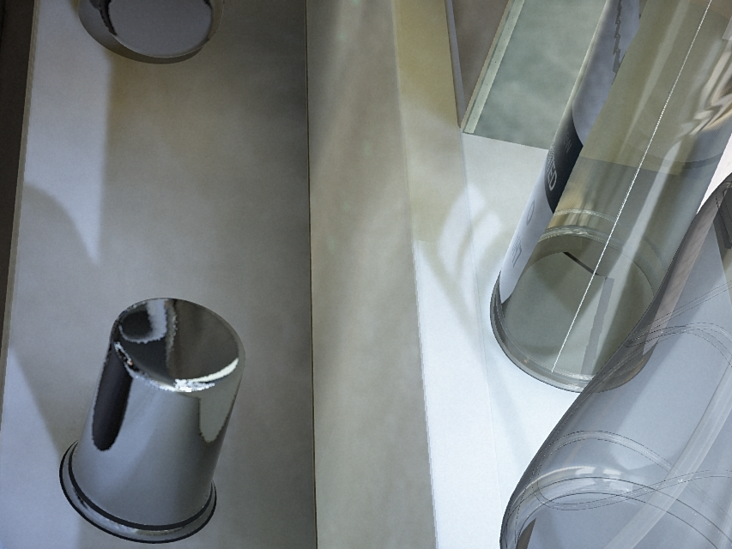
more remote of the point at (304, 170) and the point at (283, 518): The point at (304, 170).
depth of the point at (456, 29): 85.5 centimetres.
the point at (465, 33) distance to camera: 84.2 centimetres.
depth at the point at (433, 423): 70.4 centimetres.
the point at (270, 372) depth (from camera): 85.9 centimetres.
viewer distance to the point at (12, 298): 85.2 centimetres.
